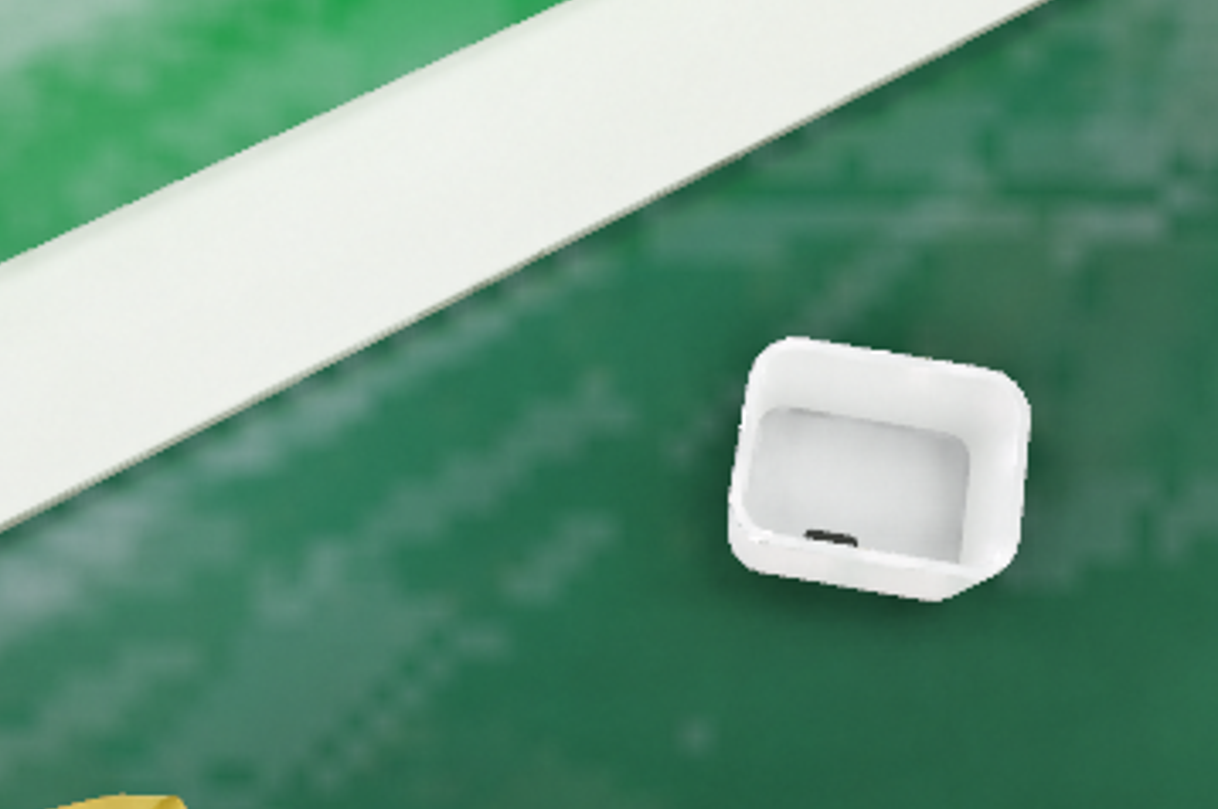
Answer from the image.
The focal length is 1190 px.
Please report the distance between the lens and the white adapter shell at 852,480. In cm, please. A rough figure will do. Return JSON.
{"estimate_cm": 19}
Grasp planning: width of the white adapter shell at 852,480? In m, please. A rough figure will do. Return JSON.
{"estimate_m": 0.04}
